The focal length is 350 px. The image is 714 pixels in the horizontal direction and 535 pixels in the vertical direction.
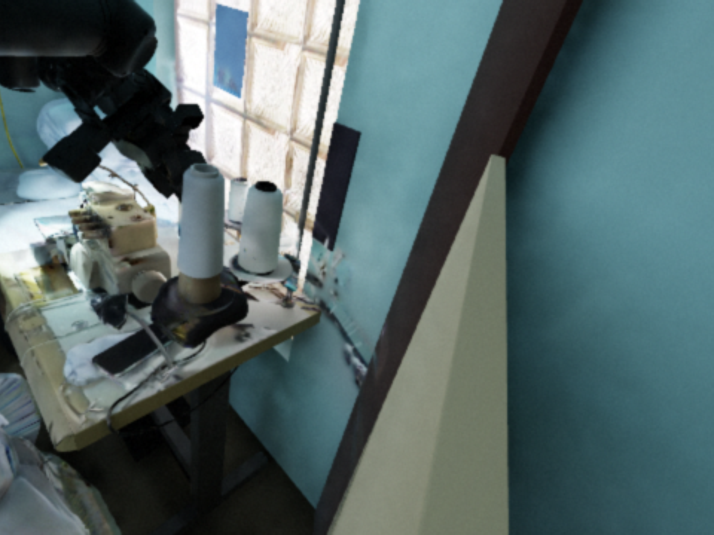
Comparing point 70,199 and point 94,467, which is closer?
point 70,199

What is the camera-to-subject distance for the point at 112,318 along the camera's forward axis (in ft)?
2.176

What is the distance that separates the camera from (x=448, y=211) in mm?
505

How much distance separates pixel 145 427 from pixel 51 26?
1.288 meters

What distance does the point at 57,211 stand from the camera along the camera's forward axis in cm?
93.1

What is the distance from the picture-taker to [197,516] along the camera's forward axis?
3.357 feet

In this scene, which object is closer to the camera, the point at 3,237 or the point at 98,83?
the point at 98,83

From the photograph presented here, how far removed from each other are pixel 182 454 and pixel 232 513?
250mm

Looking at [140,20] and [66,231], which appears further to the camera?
[66,231]

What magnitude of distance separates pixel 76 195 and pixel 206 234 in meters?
0.848

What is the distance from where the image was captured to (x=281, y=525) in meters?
1.097

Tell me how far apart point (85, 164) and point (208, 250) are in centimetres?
18.7

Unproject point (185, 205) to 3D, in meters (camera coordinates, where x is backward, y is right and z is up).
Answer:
(-0.479, -0.242, 0.086)

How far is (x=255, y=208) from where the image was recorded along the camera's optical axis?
0.597 meters

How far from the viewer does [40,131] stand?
1025 millimetres

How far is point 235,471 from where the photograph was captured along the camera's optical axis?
3.782 ft

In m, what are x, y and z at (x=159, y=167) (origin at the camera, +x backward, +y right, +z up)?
(-0.553, -0.321, 0.162)
